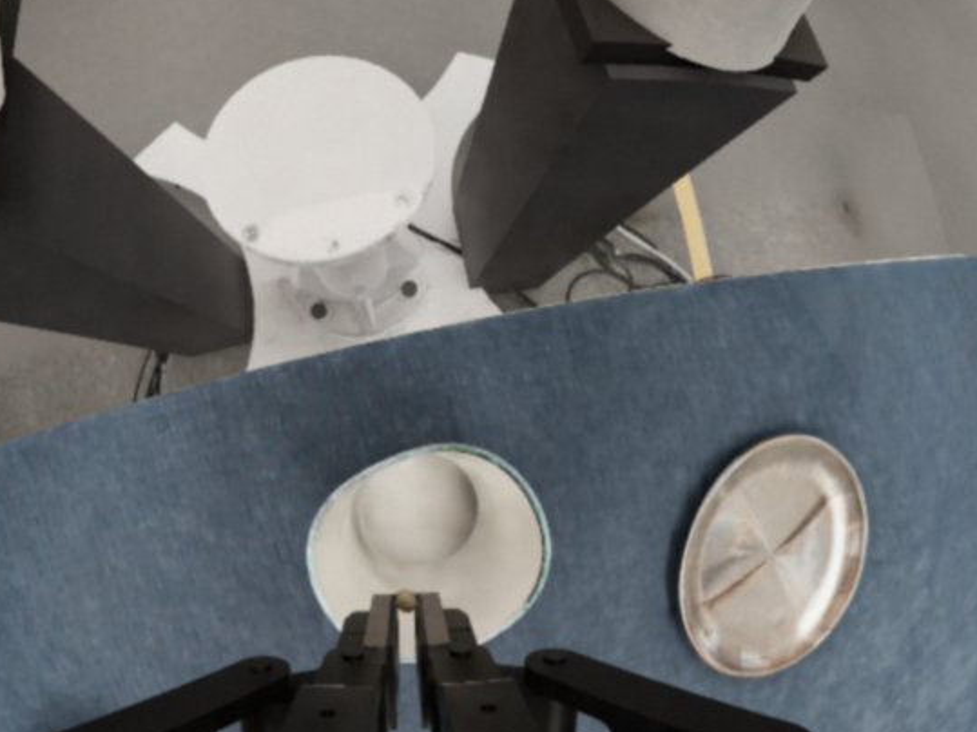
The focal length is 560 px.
Fingertips to the plate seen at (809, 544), what's the distance (inches)? Round it. Answer: The gap is 10 in.
